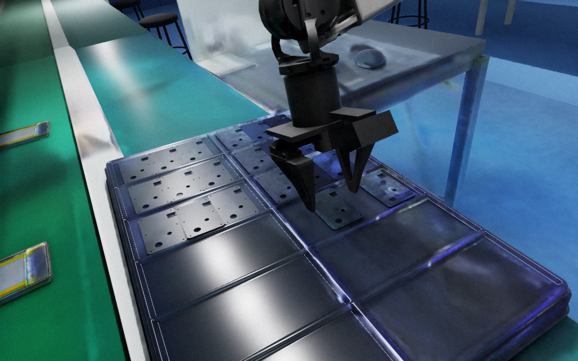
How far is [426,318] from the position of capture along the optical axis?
0.323 m

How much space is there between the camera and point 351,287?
35.6 centimetres

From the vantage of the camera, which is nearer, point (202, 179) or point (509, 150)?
point (202, 179)

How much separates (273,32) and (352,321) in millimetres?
295

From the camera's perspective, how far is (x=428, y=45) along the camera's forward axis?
1018mm

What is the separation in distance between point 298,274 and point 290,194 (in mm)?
132

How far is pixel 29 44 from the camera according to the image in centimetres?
161.4

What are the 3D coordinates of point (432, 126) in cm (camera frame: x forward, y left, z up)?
(207.0, -80.4, 30.2)

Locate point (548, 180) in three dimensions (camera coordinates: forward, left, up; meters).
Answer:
(1.592, -1.117, -0.001)

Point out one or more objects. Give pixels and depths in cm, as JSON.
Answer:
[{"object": "phone housing", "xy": [20, 279], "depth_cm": 45.4}]

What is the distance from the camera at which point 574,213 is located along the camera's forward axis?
1423mm

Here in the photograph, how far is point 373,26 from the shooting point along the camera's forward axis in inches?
48.64

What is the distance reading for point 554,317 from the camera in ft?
1.100

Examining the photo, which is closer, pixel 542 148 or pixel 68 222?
pixel 68 222

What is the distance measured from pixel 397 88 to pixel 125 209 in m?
0.664

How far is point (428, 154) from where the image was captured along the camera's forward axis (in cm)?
185.3

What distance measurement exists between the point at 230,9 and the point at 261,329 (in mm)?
1033

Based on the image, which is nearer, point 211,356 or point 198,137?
point 211,356
